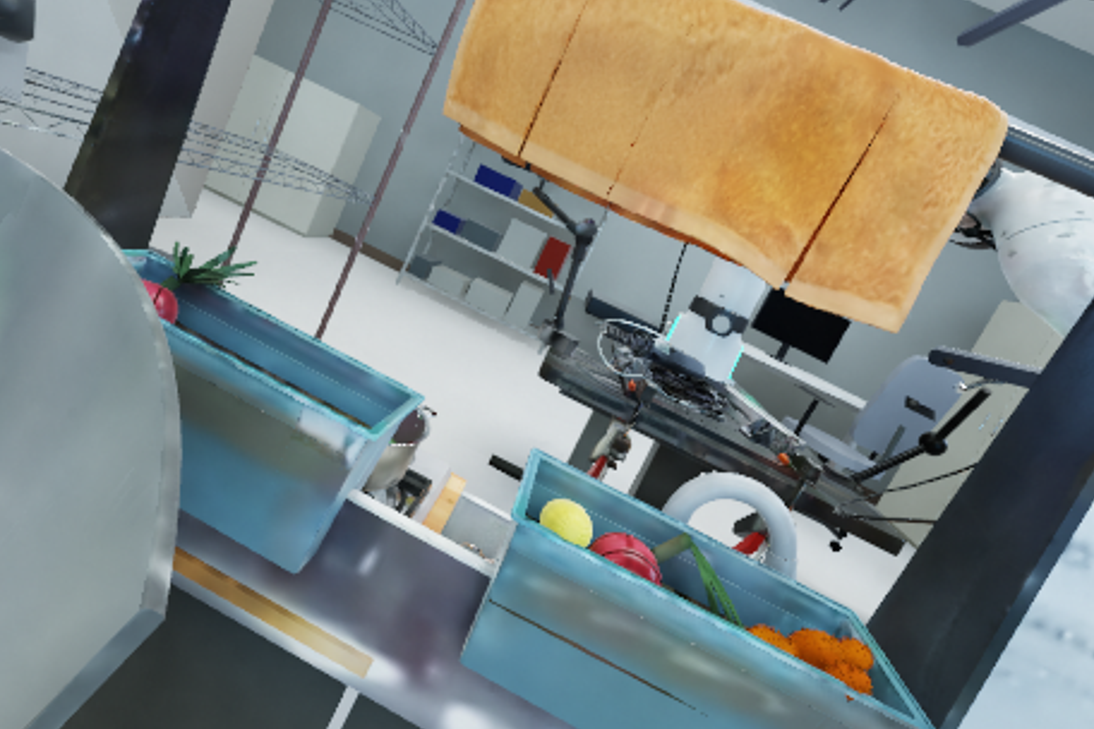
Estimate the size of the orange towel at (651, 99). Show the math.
Actual size ≈ 33.0 cm
Edges: (468, 23), (956, 226)
Size in the image = √((956 - 468)² + (226 - 23)²) = 529 px
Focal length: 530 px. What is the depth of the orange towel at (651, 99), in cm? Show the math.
Distance = focal length × actual size / size in the image = 530 × 33.0 / 529 = 33.1 cm
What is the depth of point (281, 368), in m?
0.42
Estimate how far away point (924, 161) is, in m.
0.31
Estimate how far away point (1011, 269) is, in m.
0.67
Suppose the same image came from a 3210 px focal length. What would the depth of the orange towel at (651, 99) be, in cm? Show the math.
Distance = focal length × actual size / size in the image = 3210 × 33.0 / 529 = 200.2 cm
